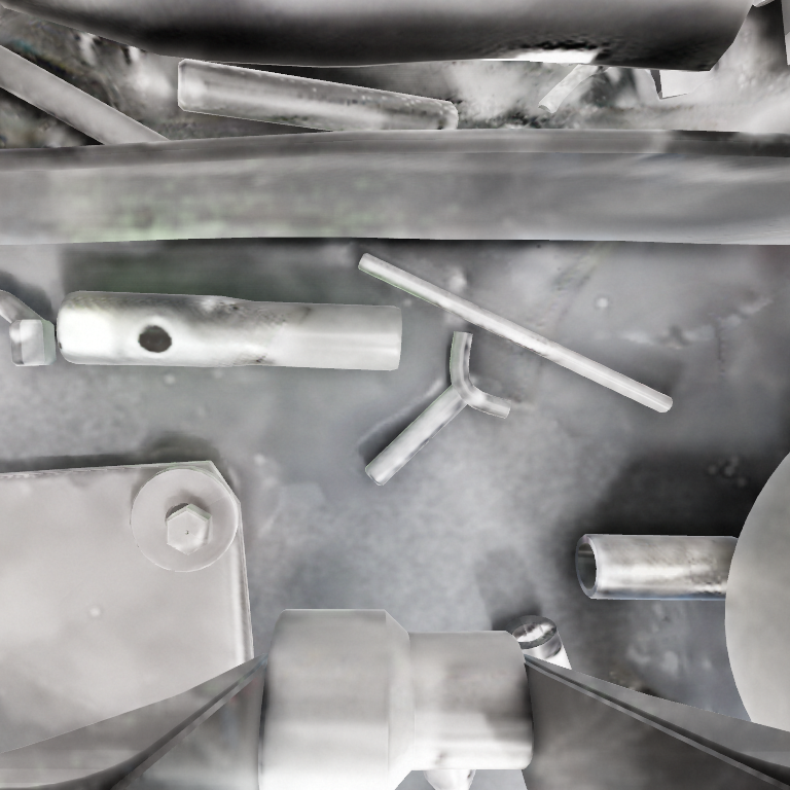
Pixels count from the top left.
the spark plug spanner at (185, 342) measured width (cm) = 2.1
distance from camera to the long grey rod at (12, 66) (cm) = 13.0
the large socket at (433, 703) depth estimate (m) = 0.092
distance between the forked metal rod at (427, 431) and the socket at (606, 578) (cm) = 6.8
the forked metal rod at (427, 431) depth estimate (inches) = 7.3
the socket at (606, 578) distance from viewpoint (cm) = 17.6
